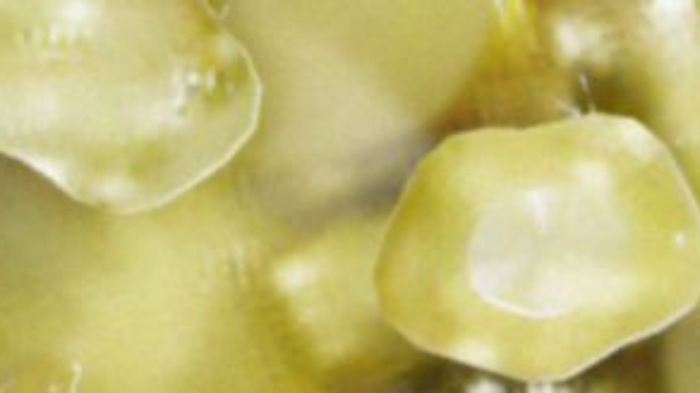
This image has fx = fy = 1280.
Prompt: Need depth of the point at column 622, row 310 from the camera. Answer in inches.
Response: about 4.3 inches

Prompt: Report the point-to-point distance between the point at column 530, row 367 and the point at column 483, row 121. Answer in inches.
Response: about 0.9 inches

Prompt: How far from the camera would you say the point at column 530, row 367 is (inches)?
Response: about 4.4 inches

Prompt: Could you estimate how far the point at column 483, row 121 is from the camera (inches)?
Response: about 4.7 inches

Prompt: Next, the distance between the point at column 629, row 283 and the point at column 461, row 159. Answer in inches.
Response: about 0.7 inches

